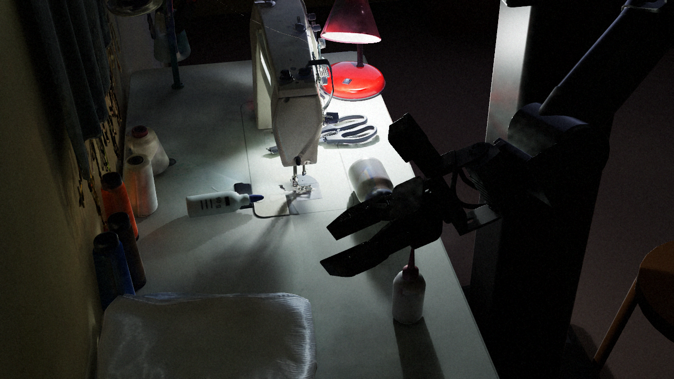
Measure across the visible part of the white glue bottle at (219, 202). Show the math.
Real size: about 10.7 cm
Edge pixels: (187, 207), (248, 199)
Apparent size = sqrt((248 - 187)^2 + (207 - 199)^2) = 62 px
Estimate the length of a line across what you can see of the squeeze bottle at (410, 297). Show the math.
Real size: about 4.6 cm
Edge pixels: (392, 296), (424, 298)
Apparent size = sqrt((424 - 392)^2 + (298 - 296)^2) = 32 px
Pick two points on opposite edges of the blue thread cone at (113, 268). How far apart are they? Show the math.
Real size: about 4.7 cm
Edge pixels: (95, 273), (127, 265)
Apparent size = sqrt((127 - 95)^2 + (273 - 265)^2) = 33 px
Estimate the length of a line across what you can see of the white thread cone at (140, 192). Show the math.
Real size: about 11.1 cm
Edge pixels: (134, 153), (144, 217)
Apparent size = sqrt((144 - 134)^2 + (217 - 153)^2) = 65 px
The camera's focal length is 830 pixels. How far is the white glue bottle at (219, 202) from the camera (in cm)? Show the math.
Depth = focal length * real size / apparent size = 830 * 10.7 / 62 = 143.2 cm
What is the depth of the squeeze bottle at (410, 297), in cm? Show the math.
Depth = focal length * real size / apparent size = 830 * 4.6 / 32 = 119.3 cm
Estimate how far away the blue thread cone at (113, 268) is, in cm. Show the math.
Depth = focal length * real size / apparent size = 830 * 4.7 / 33 = 118.2 cm
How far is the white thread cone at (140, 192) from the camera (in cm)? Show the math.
Depth = focal length * real size / apparent size = 830 * 11.1 / 65 = 141.7 cm
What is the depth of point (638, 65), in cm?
101.0
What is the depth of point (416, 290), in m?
1.18
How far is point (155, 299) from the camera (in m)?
1.21
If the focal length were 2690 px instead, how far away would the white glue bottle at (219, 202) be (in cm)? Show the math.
Depth = focal length * real size / apparent size = 2690 * 10.7 / 62 = 464.2 cm
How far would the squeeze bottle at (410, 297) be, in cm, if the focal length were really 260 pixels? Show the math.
Depth = focal length * real size / apparent size = 260 * 4.6 / 32 = 37.4 cm
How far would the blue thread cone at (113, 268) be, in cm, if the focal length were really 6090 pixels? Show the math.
Depth = focal length * real size / apparent size = 6090 * 4.7 / 33 = 867.4 cm
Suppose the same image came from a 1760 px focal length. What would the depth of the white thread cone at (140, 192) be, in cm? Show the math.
Depth = focal length * real size / apparent size = 1760 * 11.1 / 65 = 300.6 cm
